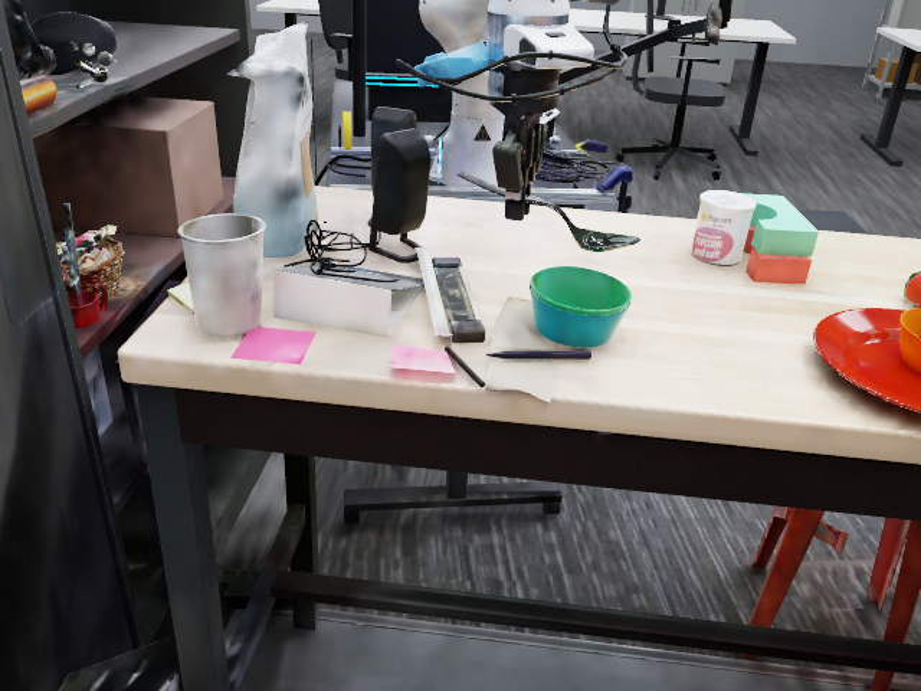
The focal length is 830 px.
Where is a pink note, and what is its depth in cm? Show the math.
Position in the image: (287, 347)
Endpoints: (241, 342), (309, 348)
Apparent span = √((309 - 241)² + (348 - 342)²) = 68 px
True span ≈ 7.7 cm
Depth = focal length · true span / apparent span = 830 · 7.7 / 68 = 94.0 cm
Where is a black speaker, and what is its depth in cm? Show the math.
Position in the image: (406, 153)
Endpoints: (394, 260), (407, 129)
Apparent span = √((407 - 394)² + (260 - 129)²) = 132 px
True span ≈ 17.7 cm
Depth = focal length · true span / apparent span = 830 · 17.7 / 132 = 111.3 cm
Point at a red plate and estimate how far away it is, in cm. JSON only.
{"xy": [867, 356], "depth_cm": 98.5}
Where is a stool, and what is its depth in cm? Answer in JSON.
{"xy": [797, 536], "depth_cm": 168.6}
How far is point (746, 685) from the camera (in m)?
1.782
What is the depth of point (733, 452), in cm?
90.0
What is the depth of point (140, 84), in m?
1.483
